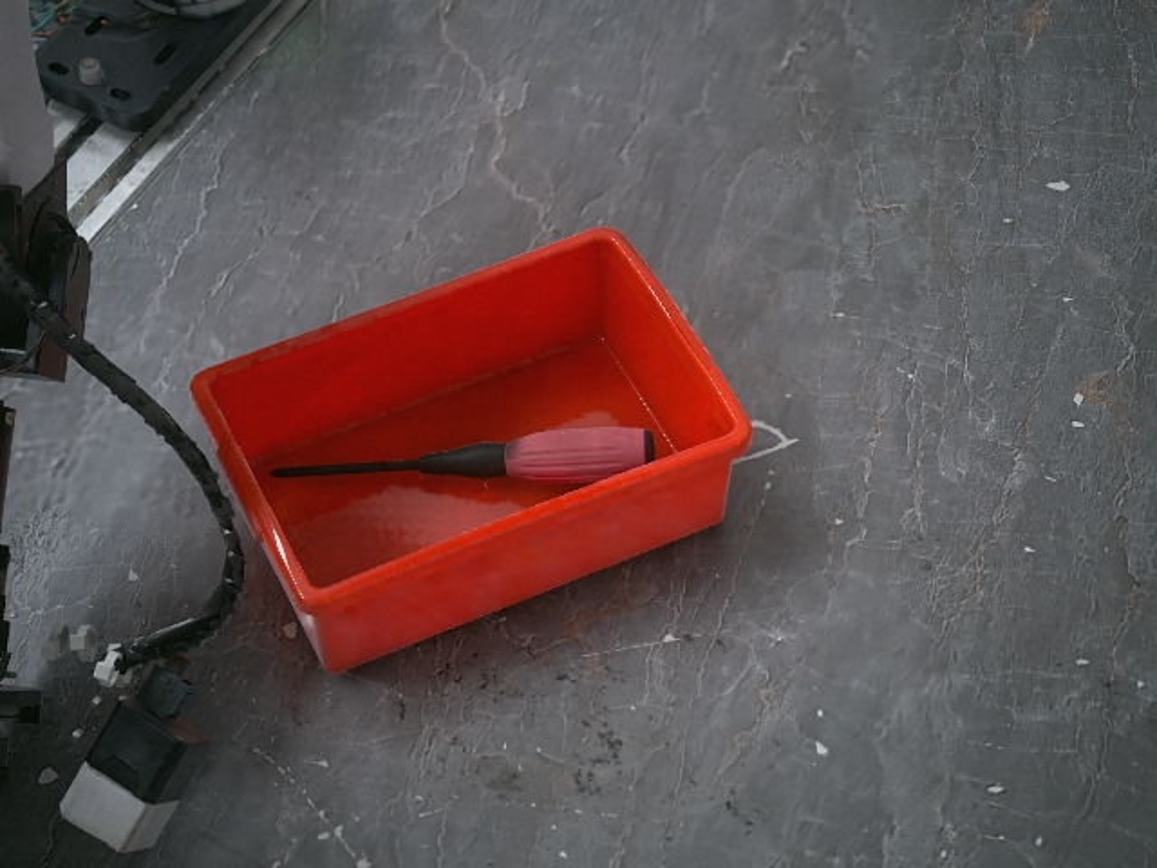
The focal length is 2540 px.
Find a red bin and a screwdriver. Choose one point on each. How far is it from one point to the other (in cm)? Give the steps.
Red bin: at (443, 556), depth ≈ 98.4 cm
Screwdriver: at (526, 456), depth ≈ 106.8 cm
Difference in the image plane ≈ 4.9 cm
Depth difference = 106.8 − 98.4 = 8.4 cm
Straight-line distance = √(difference in the image plane² + depth difference²) = √(4.9² + 8.4²) = 9.7 cm
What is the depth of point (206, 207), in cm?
118.9
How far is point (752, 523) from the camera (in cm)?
107.2
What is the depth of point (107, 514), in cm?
107.5
